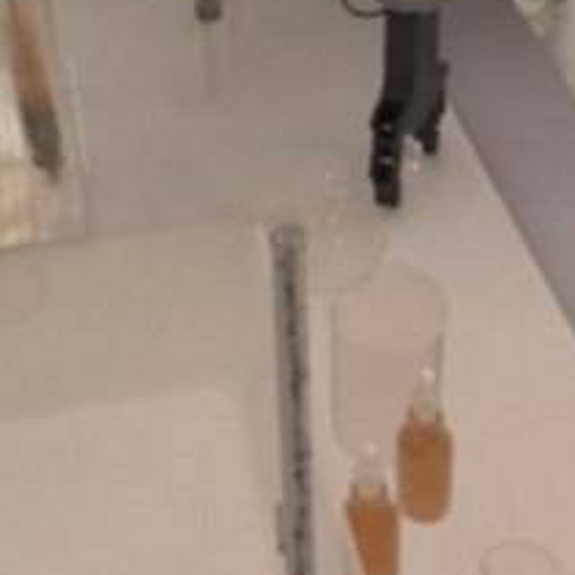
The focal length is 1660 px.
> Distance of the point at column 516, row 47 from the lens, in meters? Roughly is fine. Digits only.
1.4
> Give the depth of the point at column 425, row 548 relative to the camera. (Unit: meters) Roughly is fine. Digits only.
1.0
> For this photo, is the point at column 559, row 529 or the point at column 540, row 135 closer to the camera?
point at column 559, row 529
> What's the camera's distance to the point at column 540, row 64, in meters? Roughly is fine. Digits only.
1.4
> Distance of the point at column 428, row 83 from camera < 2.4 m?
yes
